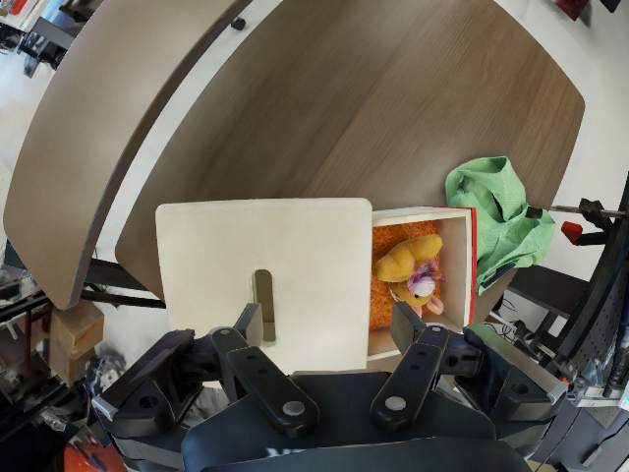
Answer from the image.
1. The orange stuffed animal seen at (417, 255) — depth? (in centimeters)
20
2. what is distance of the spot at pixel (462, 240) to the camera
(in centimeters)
21
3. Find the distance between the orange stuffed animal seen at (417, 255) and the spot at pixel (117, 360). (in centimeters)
152
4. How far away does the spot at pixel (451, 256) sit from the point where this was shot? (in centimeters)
23
